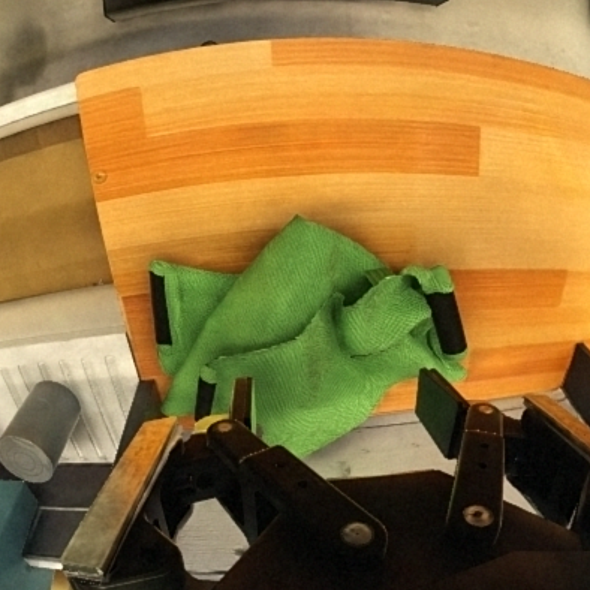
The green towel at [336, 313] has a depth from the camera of 23.0 cm.
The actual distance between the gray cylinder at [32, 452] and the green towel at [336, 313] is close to 20.4 cm.
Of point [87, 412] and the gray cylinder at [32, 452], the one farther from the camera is point [87, 412].
